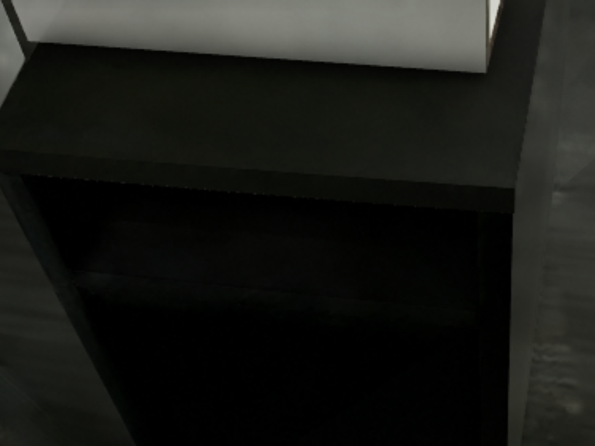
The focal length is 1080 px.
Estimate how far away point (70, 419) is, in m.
1.104
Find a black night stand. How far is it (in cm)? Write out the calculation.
Position in the image: (271, 238)
Edges: (17, 220), (541, 285)
Size in pixels = √((541 - 17)² + (285 - 220)²) = 528 px
Actual size ≈ 37.2 cm
Distance from the camera = focal length · actual size / size in pixels = 1080 · 37.2 / 528 = 76.1 cm
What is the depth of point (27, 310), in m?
1.200
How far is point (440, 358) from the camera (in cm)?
72.9
